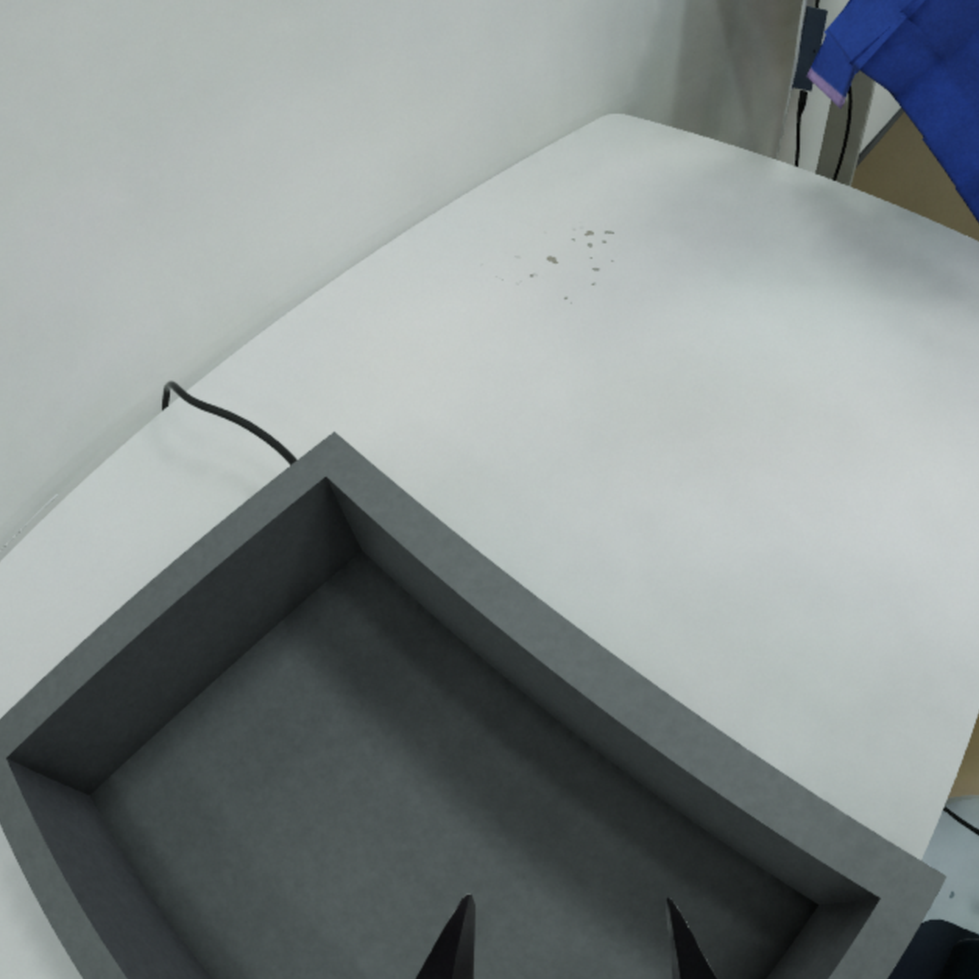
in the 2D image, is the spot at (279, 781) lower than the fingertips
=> No.
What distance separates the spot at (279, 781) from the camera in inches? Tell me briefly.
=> Depth: 11 inches.
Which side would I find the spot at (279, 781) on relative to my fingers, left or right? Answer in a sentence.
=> I'm going with left.
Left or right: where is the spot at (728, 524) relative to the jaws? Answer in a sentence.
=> It's right for the spot at (728, 524).
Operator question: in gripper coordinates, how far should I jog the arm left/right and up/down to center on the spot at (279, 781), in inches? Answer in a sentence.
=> Move 6 inches left and 5 inches down.
